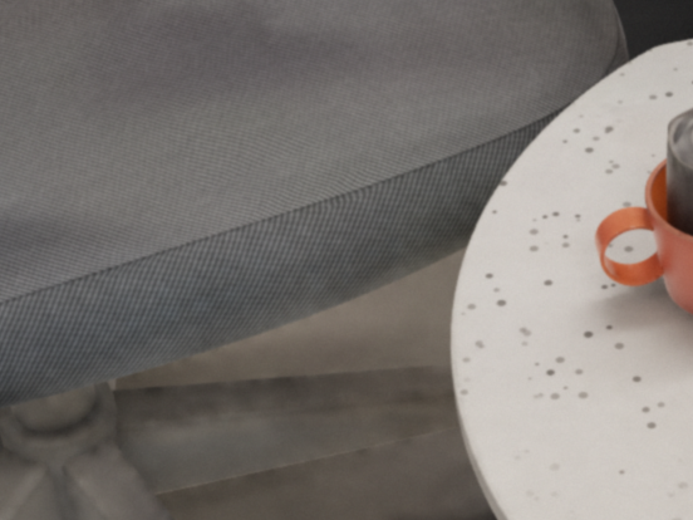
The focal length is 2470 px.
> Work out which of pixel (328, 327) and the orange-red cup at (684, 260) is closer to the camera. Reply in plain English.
That would be the orange-red cup at (684, 260).
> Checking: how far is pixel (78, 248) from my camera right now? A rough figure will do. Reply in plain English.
The camera is 1.1 m from pixel (78, 248).
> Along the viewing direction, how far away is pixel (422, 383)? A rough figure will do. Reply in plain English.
Depth: 1.5 m.
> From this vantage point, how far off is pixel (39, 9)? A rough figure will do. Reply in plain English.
It's roughly 1.2 m from the lens.
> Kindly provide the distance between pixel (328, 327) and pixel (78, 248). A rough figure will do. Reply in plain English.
My estimate is 0.7 m.
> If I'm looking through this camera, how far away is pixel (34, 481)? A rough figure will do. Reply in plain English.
I'd estimate 1.4 m.
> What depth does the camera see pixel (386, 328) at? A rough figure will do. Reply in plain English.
That's 1.7 m.
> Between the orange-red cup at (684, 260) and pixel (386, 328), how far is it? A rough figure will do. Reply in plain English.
Around 0.9 m.
